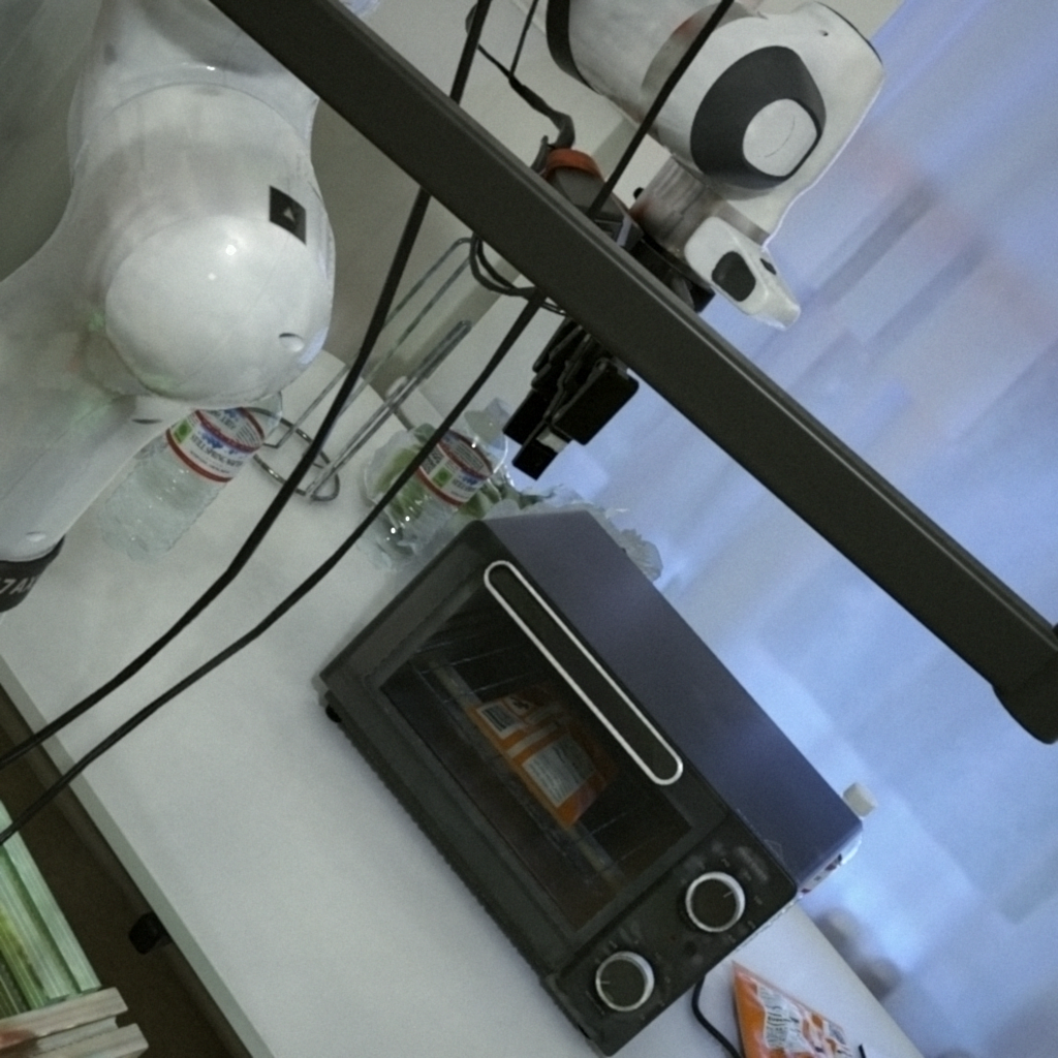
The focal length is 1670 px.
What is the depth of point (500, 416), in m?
1.504
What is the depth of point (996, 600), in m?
0.520
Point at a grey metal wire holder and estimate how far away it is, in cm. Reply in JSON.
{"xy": [299, 491], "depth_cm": 153.9}
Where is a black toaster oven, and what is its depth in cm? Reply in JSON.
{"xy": [537, 781], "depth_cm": 122.8}
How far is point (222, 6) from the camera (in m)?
0.524
